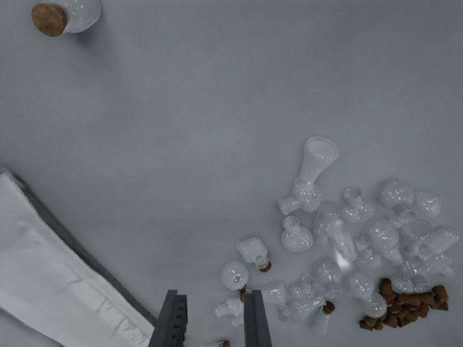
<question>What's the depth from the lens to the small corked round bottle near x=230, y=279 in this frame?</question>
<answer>20.0 centimeters</answer>
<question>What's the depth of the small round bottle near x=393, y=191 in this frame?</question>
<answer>15.6 centimeters</answer>
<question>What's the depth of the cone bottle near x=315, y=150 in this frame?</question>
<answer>14.0 centimeters</answer>
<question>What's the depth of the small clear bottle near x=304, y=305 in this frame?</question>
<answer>23.3 centimeters</answer>
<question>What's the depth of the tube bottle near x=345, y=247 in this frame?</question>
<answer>18.7 centimeters</answer>
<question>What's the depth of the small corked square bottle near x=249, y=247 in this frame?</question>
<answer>19.1 centimeters</answer>
